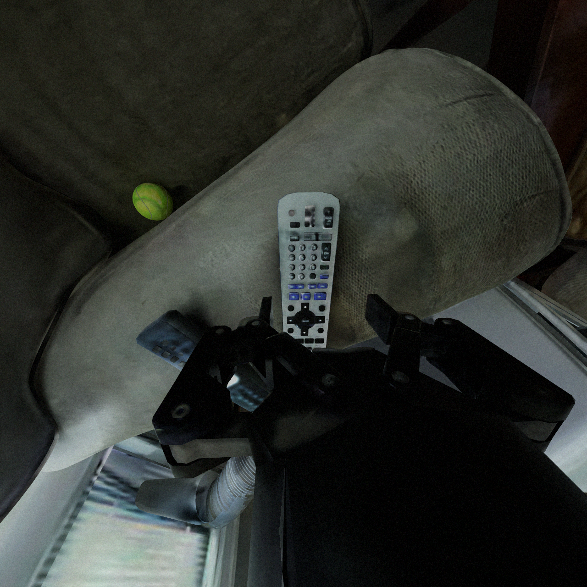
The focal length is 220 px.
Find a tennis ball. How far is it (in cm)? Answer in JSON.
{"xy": [144, 194], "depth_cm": 35.9}
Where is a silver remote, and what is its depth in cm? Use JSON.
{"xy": [302, 258], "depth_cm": 18.5}
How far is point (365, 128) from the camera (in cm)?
20.5
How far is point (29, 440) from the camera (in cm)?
28.8
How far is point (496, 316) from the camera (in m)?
0.298
